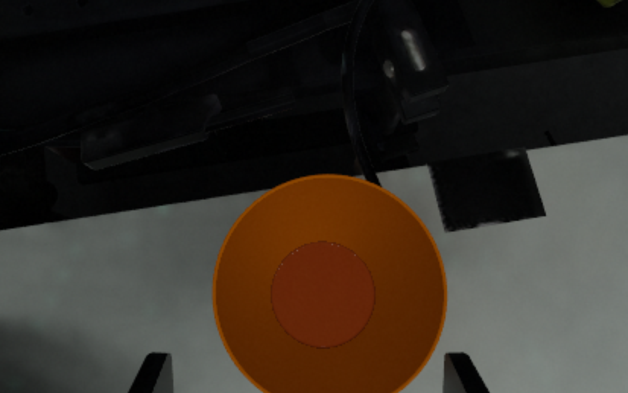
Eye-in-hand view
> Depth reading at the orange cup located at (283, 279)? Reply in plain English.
Somewhere near 10.2 inches.
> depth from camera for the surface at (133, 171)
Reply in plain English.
The surface at (133, 171) sits about 38.7 inches away.
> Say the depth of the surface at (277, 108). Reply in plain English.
I'd estimate 9.3 inches.
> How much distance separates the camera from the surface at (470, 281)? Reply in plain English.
About 10.3 inches from the camera.
